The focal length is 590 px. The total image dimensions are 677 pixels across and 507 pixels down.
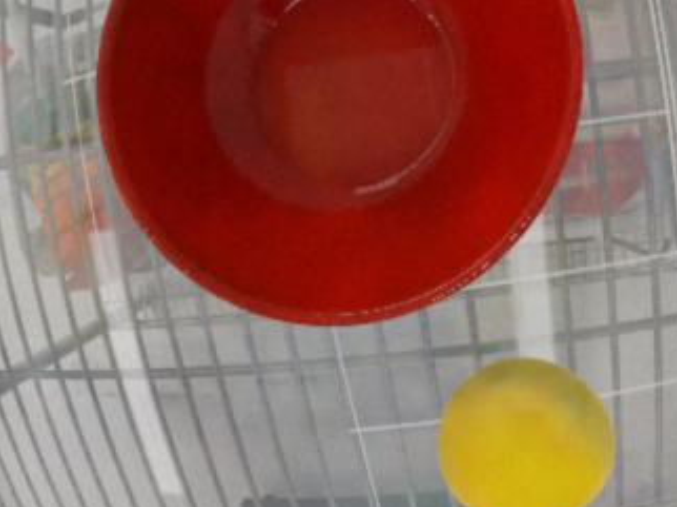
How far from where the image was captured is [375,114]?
0.729ft

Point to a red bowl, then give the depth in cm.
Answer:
(413, 74), 21.6 cm

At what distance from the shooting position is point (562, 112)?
6.28 inches

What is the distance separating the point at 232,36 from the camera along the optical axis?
8.70 inches

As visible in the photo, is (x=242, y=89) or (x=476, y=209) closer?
(x=476, y=209)

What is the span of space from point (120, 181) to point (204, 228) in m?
0.034

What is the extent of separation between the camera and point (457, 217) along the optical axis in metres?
0.198

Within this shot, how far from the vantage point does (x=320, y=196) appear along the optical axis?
0.230 m

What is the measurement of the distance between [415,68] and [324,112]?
3.9cm

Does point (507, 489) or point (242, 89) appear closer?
point (507, 489)

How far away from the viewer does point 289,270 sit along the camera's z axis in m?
0.205

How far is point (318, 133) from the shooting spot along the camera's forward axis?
22.8cm

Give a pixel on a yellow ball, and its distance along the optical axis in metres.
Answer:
(493, 430), 0.188 metres

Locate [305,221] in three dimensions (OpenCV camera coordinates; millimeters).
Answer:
(-12, -12, 225)

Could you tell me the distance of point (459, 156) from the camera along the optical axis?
0.694ft

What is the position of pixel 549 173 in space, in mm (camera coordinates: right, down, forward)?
(61, -23, 162)

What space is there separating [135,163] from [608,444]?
19.2 centimetres

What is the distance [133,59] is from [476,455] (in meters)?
0.180

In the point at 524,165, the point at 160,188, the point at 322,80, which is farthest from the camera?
the point at 322,80
